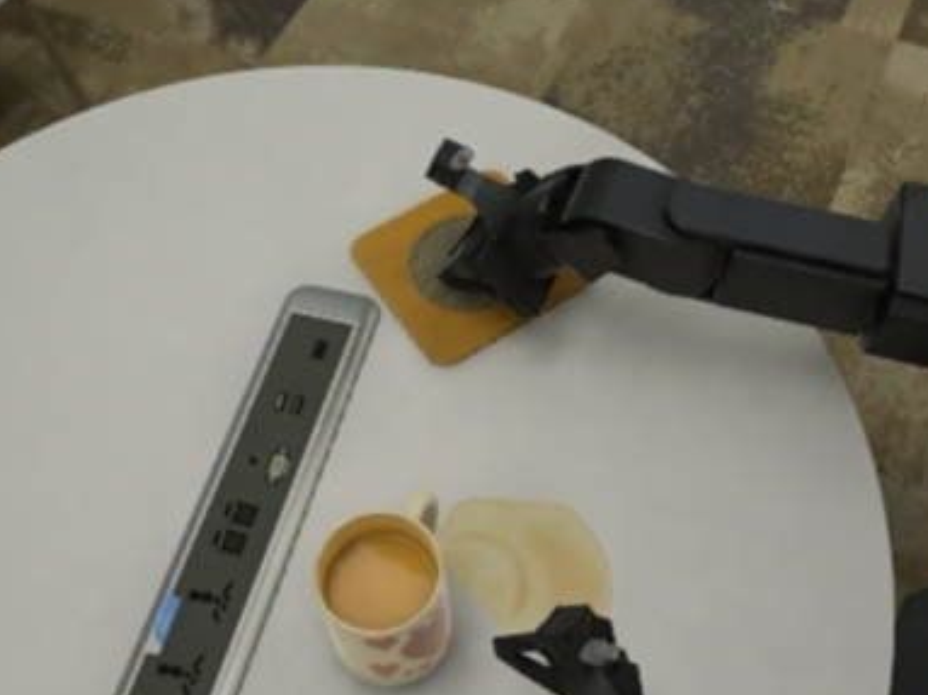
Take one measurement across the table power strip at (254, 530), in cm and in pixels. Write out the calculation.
True size ≈ 8.0 cm
Edge pixels: (196, 505), (292, 547)
Apparent size = √((292 - 196)² + (547 - 505)²) = 105 px
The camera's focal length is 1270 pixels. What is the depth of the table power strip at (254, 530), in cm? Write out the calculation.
Distance from the camera = focal length × true size / apparent size = 1270 × 8.0 / 105 = 96.8 cm
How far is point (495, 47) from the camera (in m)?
2.234
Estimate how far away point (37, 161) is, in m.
1.160
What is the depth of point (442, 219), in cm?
107.8
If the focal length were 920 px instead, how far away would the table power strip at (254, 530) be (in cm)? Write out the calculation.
Distance from the camera = focal length × true size / apparent size = 920 × 8.0 / 105 = 70.1 cm
